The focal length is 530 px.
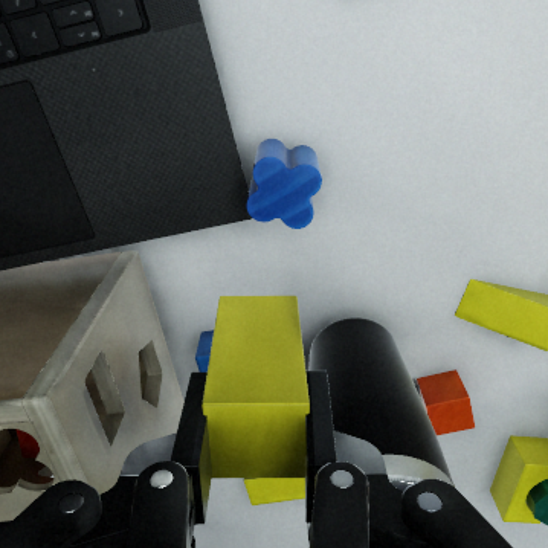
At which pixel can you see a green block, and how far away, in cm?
(547,493), 37.0 cm

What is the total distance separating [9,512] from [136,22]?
0.247 m

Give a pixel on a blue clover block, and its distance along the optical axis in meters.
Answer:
(284, 199), 0.275 meters

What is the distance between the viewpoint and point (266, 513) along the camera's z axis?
445 mm

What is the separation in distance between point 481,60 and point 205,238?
7.34 inches

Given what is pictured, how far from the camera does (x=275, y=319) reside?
0.178 meters

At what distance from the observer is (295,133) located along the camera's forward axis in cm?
30.1

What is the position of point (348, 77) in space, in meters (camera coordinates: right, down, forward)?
(0.041, -0.107, 0.286)

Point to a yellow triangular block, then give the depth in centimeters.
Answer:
(493, 315), 34.0 centimeters

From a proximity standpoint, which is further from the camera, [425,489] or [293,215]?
[293,215]

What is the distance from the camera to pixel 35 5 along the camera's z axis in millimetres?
261

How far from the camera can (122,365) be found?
28.7 centimetres

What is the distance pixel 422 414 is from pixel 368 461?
153 mm

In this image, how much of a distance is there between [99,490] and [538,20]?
317 millimetres

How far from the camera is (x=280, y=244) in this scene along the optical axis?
0.332 metres

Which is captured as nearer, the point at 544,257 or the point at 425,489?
the point at 425,489

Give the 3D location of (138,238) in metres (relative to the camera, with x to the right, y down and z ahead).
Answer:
(-0.081, -0.021, 0.316)

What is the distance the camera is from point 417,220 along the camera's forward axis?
0.323m

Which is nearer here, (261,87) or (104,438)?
(104,438)

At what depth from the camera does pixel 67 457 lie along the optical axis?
222mm
